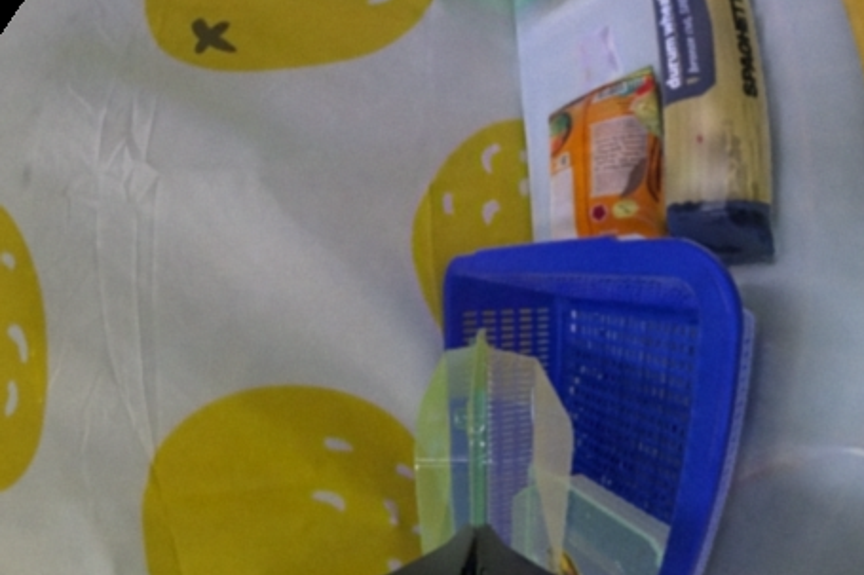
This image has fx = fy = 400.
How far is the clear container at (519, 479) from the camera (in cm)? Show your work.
Physical size ≈ 6.6 cm
Opposite edges: (415, 439), (571, 456)
Apparent size = sqrt((571 - 415)^2 + (456 - 439)^2) = 157 px
Depth = focal length * physical size / apparent size = 400 * 6.6 / 157 = 16.8 cm
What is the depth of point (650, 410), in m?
0.274
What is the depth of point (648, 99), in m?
0.219
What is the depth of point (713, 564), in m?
0.228
